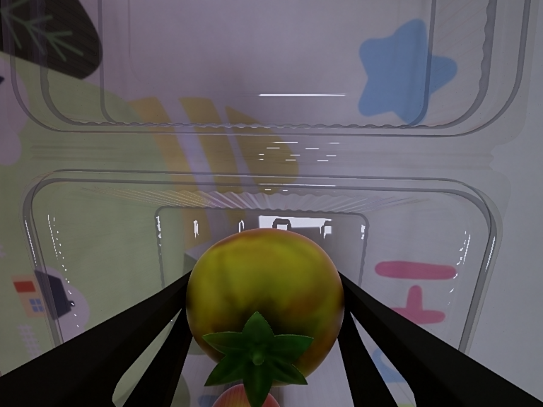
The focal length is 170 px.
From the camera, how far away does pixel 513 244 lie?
12.5 centimetres

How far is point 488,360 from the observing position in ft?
0.472

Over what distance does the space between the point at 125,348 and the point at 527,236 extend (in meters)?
0.233

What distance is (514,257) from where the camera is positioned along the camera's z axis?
0.415 feet

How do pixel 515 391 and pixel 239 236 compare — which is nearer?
pixel 515 391

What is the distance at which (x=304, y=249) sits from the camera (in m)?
0.076

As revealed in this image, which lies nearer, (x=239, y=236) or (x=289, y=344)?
(x=289, y=344)

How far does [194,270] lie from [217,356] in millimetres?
33

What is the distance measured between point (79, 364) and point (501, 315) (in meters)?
0.247

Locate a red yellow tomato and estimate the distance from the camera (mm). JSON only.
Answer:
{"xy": [280, 279], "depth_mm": 65}

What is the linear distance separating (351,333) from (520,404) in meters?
0.054

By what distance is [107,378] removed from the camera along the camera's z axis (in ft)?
0.138

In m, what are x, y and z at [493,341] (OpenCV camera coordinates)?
(0.179, 0.111, 0.140)

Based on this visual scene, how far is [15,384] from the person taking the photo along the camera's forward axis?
0.035 m

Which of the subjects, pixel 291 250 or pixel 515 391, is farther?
pixel 291 250

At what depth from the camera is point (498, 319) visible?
0.447 ft

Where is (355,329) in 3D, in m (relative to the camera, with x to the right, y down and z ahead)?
(0.040, 0.061, 0.084)

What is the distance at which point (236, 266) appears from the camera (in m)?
0.068
